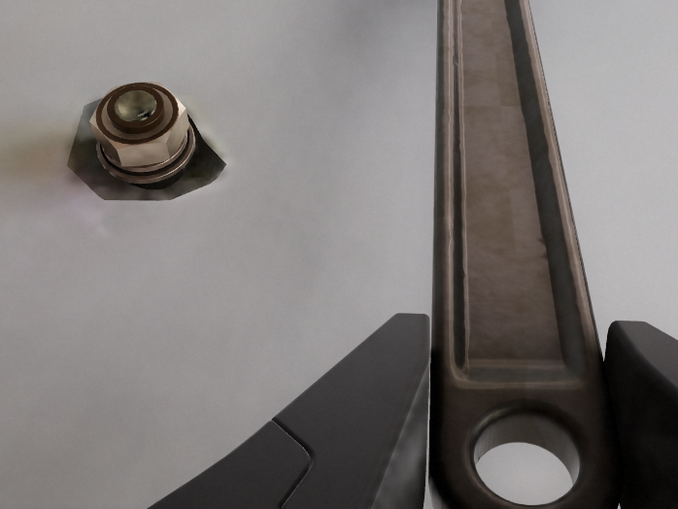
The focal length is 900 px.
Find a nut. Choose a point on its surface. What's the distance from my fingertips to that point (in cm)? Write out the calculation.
Where the fingertips would meet: pixel (499, 358), depth: about 10.8 cm
Nut: pixel (174, 126), depth: about 17.3 cm
Ahead = object depth - fingertip depth = 17.3 - 10.8 = 6.5 cm
Right of the fingertips: about -5.7 cm
Down from the fingertips: about -3.5 cm
Distance = sqrt(ahead^2 + right^2 + down^2) = sqrt(6.5^2 + (-5.7)^2 + (-3.5)^2) = 9.3 cm
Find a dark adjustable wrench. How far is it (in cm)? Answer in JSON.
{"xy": [500, 339], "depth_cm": 10.9}
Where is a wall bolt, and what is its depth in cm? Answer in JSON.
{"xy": [162, 176], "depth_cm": 17.7}
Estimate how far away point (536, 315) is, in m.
0.112
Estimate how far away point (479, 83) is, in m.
0.150
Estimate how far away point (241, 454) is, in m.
0.066
